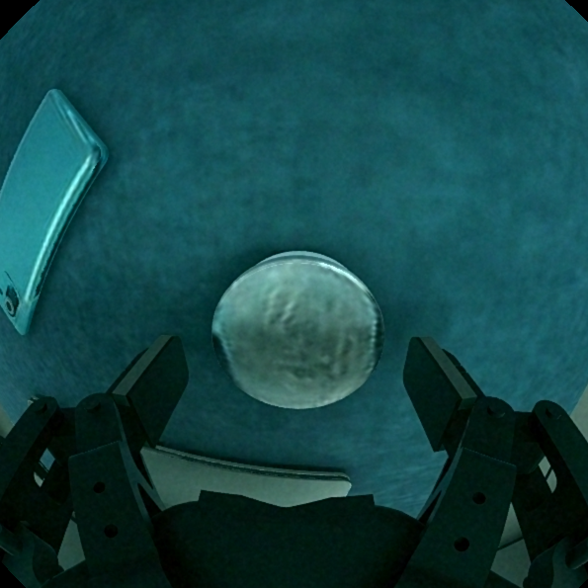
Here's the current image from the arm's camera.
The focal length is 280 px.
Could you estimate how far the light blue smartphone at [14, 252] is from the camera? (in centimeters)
That's 11.3 centimeters.

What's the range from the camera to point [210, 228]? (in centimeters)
Its depth is about 11.7 centimeters.

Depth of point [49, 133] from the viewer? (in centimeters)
That's 8.9 centimeters.

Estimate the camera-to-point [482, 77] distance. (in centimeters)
Approximately 8.2 centimeters.

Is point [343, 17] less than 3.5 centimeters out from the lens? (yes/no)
No.

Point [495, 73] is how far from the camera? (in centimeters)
Roughly 7.9 centimeters from the viewpoint.

